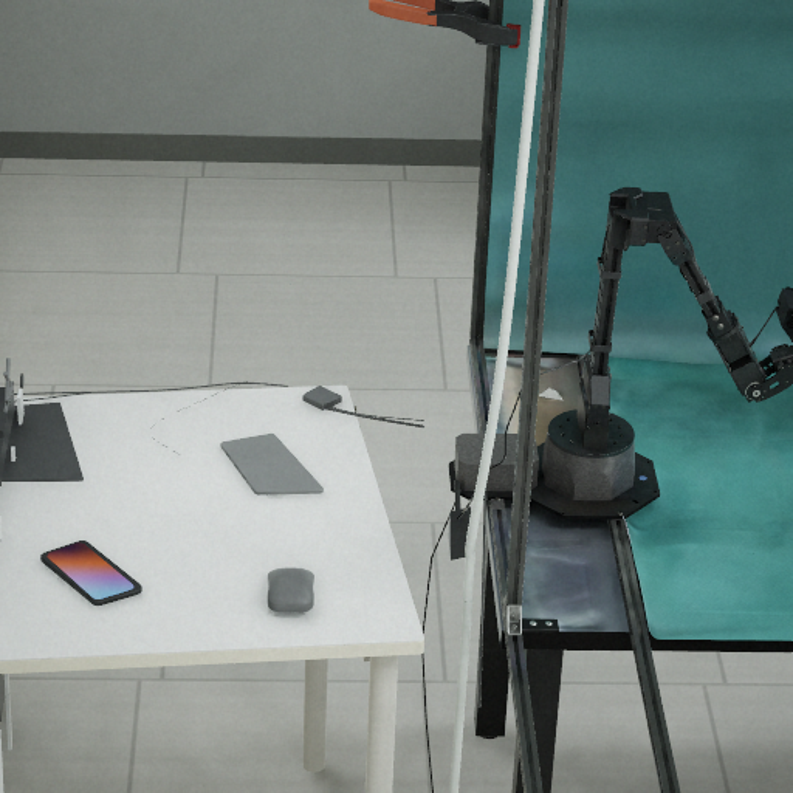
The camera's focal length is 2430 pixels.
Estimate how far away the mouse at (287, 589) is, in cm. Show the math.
Physical size ≈ 5.9 cm
Opposite edges: (268, 589), (312, 589)
Size in pixels = 312 − 268 = 44 px
Distance from the camera = focal length × physical size ÷ size in pixels = 2430 × 5.9 ÷ 44 = 325.8 cm
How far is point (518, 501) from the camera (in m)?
3.089
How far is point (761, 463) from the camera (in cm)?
357.7
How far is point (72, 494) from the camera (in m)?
3.472
